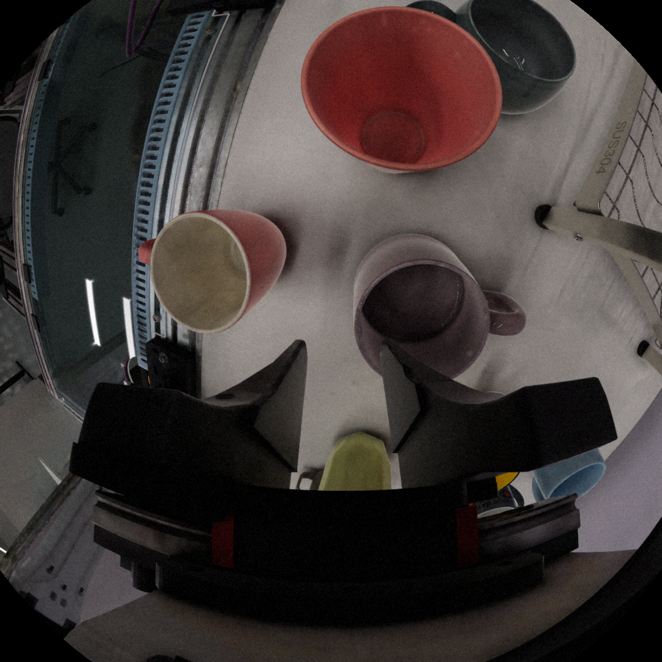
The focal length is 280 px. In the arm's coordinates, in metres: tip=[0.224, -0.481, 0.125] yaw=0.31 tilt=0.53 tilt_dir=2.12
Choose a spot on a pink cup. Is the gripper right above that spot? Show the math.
Pink cup: at (218, 288)
Going straight down, the gripper lands at: (354, 294)
Error right in the picture: about -0.121 m
Error up in the picture: about 0.001 m
Picture right, in the arm's axes = (cos(yaw), sin(yaw)) = (cos(0.31), sin(0.31)) = (0.952, 0.305)
Picture up, in the arm's axes = (-sin(yaw), cos(yaw)) = (-0.305, 0.952)
Move = error right * picture right + error up * picture up = -0.121 * (0.952, 0.305) + 0.001 * (-0.305, 0.952) = (-0.115, -0.036) m
Goal = tip + move = (0.224, -0.481) + (-0.115, -0.036) = (0.109, -0.517) m
Distance to move = sqrt((-0.115)^2 + (-0.036)^2) = 0.121 m
Lined up (within 0.02 m)? 0.121 >= 0.02, so no
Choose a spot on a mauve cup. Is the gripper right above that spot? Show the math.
Mauve cup: at (410, 272)
Going straight down, the gripper lands at: (354, 294)
Error right in the picture: about 0.045 m
Error up in the picture: about 0.007 m
Picture right, in the arm's axes = (cos(yaw), sin(yaw)) = (cos(0.31), sin(0.31)) = (0.952, 0.305)
Picture up, in the arm's axes = (-sin(yaw), cos(yaw)) = (-0.305, 0.952)
Move = error right * picture right + error up * picture up = 0.045 * (0.952, 0.305) + 0.007 * (-0.305, 0.952) = (0.041, 0.020) m
Goal = tip + move = (0.224, -0.481) + (0.041, 0.020) = (0.265, -0.461) m
Distance to move = sqrt(0.041^2 + 0.020^2) = 0.046 m
Lined up (within 0.02 m)? 0.046 >= 0.02, so no
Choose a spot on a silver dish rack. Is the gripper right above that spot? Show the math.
Silver dish rack: at (578, 224)
Going straight down, the gripper lands at: (354, 294)
Error right in the picture: about 0.170 m
Error up in the picture: about 0.069 m
Picture right, in the arm's axes = (cos(yaw), sin(yaw)) = (cos(0.31), sin(0.31)) = (0.952, 0.305)
Picture up, in the arm's axes = (-sin(yaw), cos(yaw)) = (-0.305, 0.952)
Move = error right * picture right + error up * picture up = 0.170 * (0.952, 0.305) + 0.069 * (-0.305, 0.952) = (0.141, 0.118) m
Goal = tip + move = (0.224, -0.481) + (0.141, 0.118) = (0.365, -0.363) m
Distance to move = sqrt(0.141^2 + 0.118^2) = 0.184 m
Lined up (within 0.02 m)? 0.184 >= 0.02, so no
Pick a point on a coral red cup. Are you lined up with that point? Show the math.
Coral red cup: at (384, 85)
Going straight down, the gripper lands at: (354, 294)
Error right in the picture: about 0.023 m
Error up in the picture: about 0.156 m
Picture right, in the arm's axes = (cos(yaw), sin(yaw)) = (cos(0.31), sin(0.31)) = (0.952, 0.305)
Picture up, in the arm's axes = (-sin(yaw), cos(yaw)) = (-0.305, 0.952)
Move = error right * picture right + error up * picture up = 0.023 * (0.952, 0.305) + 0.156 * (-0.305, 0.952) = (-0.026, 0.156) m
Goal = tip + move = (0.224, -0.481) + (-0.026, 0.156) = (0.198, -0.325) m
Distance to move = sqrt((-0.026)^2 + 0.156^2) = 0.158 m
Lined up (within 0.02 m)? 0.158 >= 0.02, so no
